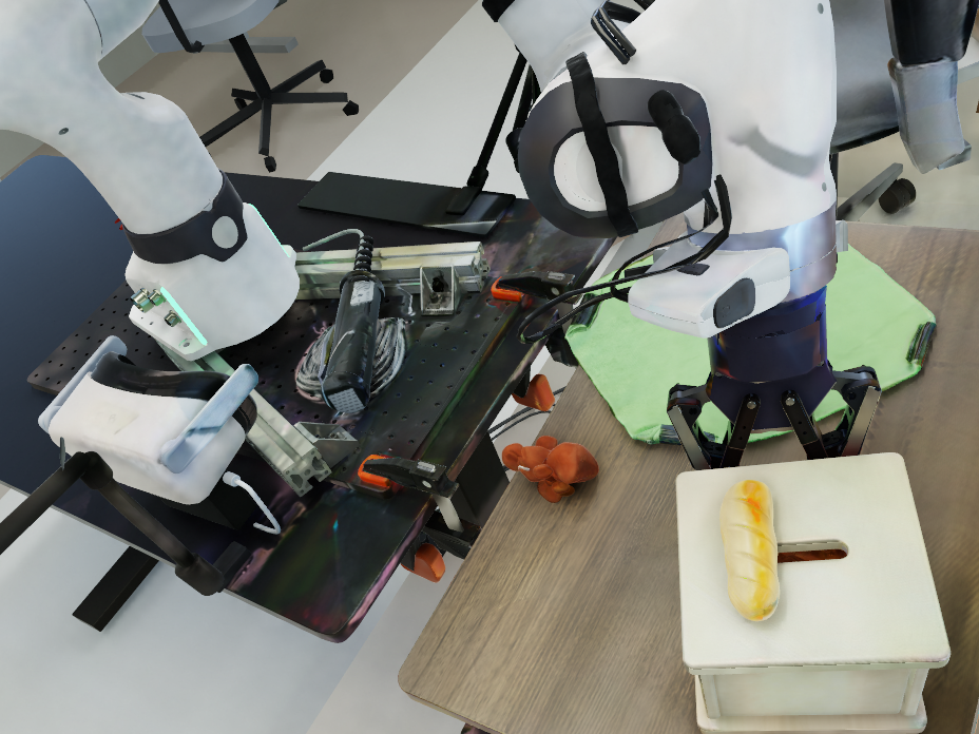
What gripper opening do I need for the yellow bread roll seen at (x=753, y=536) (cm)? Digits only.
3.2
How far back from the lens is the flat black slab seen at (x=358, y=195) (cm)? Digits only.
114.4
depth of the orange plush toy seen at (x=530, y=461)
Measure in cm. Digits only.
74.1
Distance between the orange plush toy seen at (x=530, y=461) and the yellow bread roll seen at (x=753, y=536) please
Measure in cm. Digits only.
26.6
